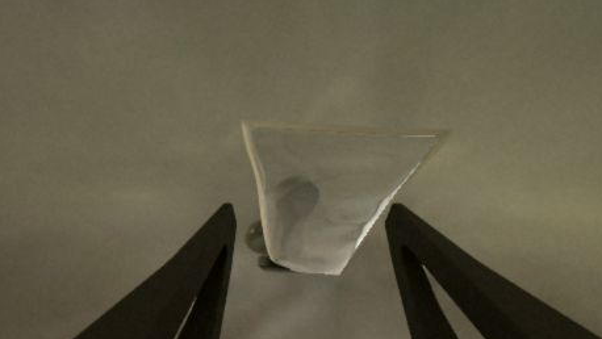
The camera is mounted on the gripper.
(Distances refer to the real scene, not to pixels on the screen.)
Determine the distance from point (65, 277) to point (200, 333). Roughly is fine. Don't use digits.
Twelve centimetres.

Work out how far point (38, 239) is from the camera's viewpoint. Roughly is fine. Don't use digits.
Ten centimetres.

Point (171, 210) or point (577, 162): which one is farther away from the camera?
Point (171, 210).

